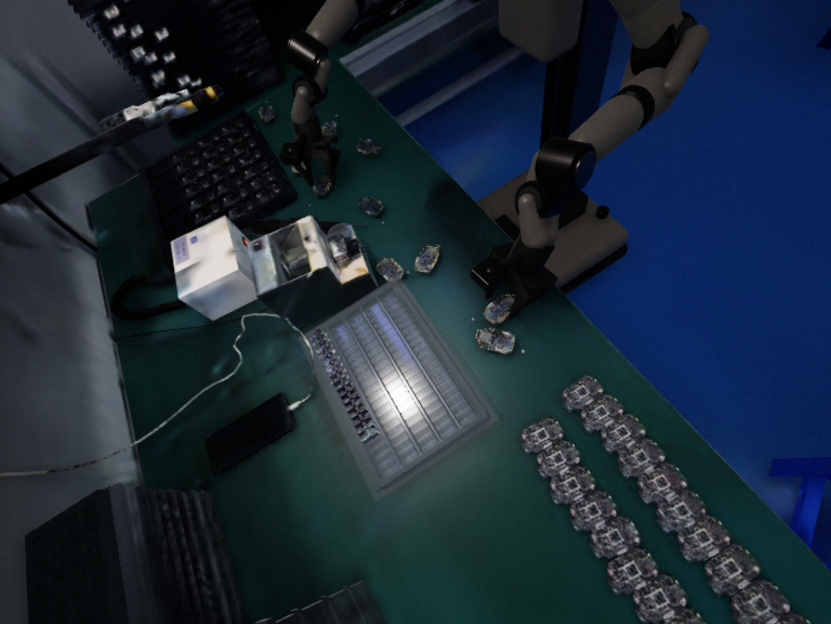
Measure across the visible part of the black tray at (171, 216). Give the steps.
Physical span ≈ 33.9 cm
Opposite edges: (153, 222), (273, 153)
Span in pixels = √((273 - 153)² + (222 - 153)²) = 138 px
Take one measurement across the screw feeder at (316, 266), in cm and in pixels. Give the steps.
Physical span ≈ 21.3 cm
Opposite edges: (256, 293), (364, 245)
Span in pixels = √((364 - 256)² + (293 - 245)²) = 118 px
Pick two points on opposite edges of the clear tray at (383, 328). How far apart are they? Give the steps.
Physical span ≈ 30.7 cm
Opposite edges: (338, 312), (437, 460)
Span in pixels = √((437 - 338)² + (460 - 312)²) = 178 px
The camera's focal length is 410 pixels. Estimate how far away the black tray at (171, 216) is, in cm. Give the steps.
Distance from the camera = focal length × physical span / span in pixels = 410 × 33.9 / 138 = 100.7 cm
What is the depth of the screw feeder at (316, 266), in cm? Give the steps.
Distance from the camera = focal length × physical span / span in pixels = 410 × 21.3 / 118 = 74.0 cm
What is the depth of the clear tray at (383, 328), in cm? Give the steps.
Distance from the camera = focal length × physical span / span in pixels = 410 × 30.7 / 178 = 70.7 cm
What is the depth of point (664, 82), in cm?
58.7
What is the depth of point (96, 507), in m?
0.499
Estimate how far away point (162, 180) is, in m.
1.075
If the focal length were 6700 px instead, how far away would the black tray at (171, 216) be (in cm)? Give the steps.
Distance from the camera = focal length × physical span / span in pixels = 6700 × 33.9 / 138 = 1645.9 cm
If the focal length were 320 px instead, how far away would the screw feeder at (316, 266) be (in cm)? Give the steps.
Distance from the camera = focal length × physical span / span in pixels = 320 × 21.3 / 118 = 57.8 cm
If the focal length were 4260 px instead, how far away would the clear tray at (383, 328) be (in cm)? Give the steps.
Distance from the camera = focal length × physical span / span in pixels = 4260 × 30.7 / 178 = 734.7 cm
